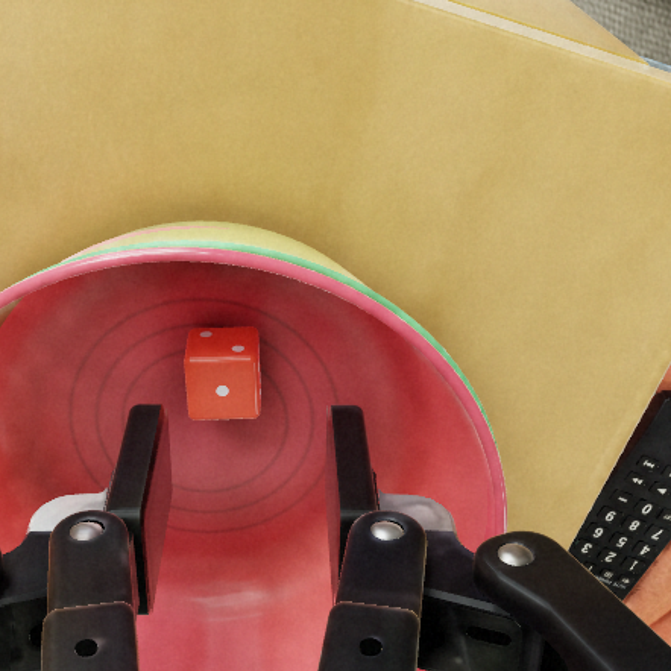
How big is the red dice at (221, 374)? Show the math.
Actual size ≈ 2.0 cm
Edge pixels: (220, 328), (223, 418)
Apparent size = sqrt((223 - 220)^2 + (418 - 328)^2) = 90 px
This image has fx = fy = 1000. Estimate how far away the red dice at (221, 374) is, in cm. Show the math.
Distance = focal length * actual size / apparent size = 1000 * 2.0 / 90 = 22.2 cm
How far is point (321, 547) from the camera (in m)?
0.245
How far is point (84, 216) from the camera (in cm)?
21.1
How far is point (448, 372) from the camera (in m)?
0.173
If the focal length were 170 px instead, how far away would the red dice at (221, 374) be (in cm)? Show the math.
Distance = focal length * actual size / apparent size = 170 * 2.0 / 90 = 3.8 cm
